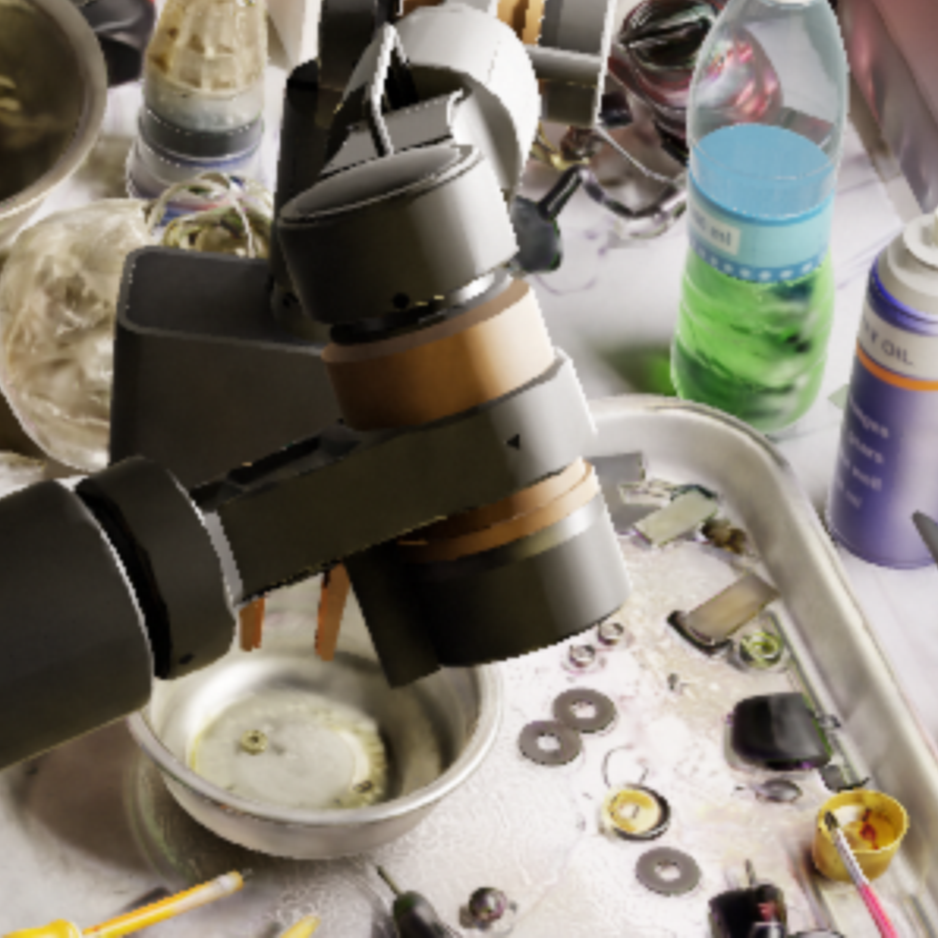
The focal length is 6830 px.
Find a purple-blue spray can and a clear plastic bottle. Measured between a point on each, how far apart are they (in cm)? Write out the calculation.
Purple-blue spray can: at (923, 322), depth ≈ 255.7 cm
Clear plastic bottle: at (747, 350), depth ≈ 265.5 cm
Offset across the image ≈ 5.9 cm
Depth offset = 265.5 - 255.7 = 9.8 cm
Straight-line distance = sqrt(offset across the image^2 + depth offset^2) = sqrt(5.9^2 + 9.8^2) = 11.4 cm
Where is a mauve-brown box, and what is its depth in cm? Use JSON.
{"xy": [914, 33], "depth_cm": 281.5}
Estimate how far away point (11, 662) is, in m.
1.94
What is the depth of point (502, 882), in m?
2.49
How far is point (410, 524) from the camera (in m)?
1.99
